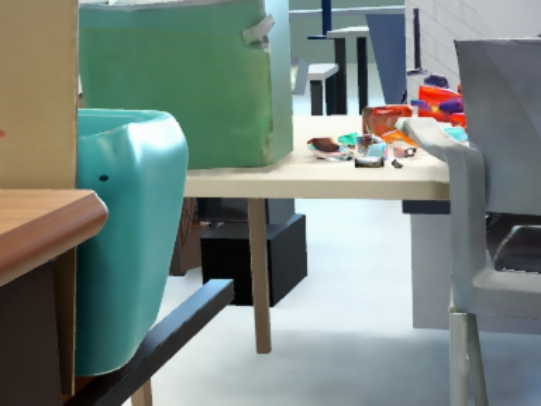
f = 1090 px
Can you tell how far pixel (486, 86) is from the camera? About 1.55 m.
Is pixel (259, 55) nearer to the camera than the grey chair seen at (520, 83), or the other way round? The grey chair seen at (520, 83).
How far away from the viewer does pixel (61, 353) sit? About 0.71 m.
What's the 3D distance pixel (486, 86) to the grey chair seen at (520, 83)? About 0.05 m.
what depth is pixel (279, 148) at About 1.90 m.
Quick one: depth of pixel (96, 222)? About 0.67 m.
Which is farther from the spot the photo was taken from, pixel (214, 300) or pixel (483, 224)? Pixel (483, 224).
how far pixel (259, 55) from pixel (279, 148) About 0.18 m.
